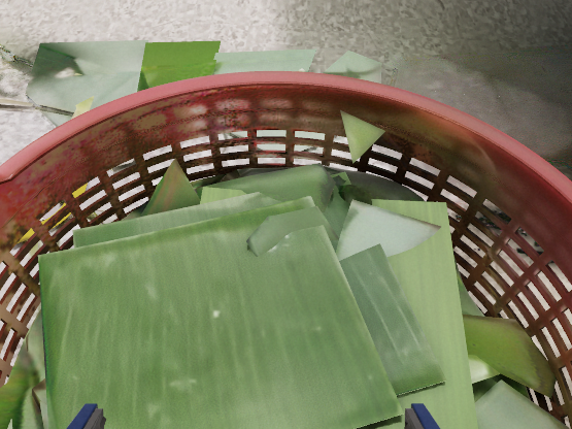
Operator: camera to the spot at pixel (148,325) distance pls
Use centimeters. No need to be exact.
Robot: 40 centimeters
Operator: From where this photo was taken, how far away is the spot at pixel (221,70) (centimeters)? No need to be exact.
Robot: 79 centimeters
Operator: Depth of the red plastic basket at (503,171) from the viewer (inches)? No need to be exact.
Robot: 18 inches
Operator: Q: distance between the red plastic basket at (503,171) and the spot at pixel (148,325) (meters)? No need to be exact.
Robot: 0.27 meters
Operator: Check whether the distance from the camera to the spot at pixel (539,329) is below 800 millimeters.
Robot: yes
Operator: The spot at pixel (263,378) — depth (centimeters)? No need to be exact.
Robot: 38 centimeters
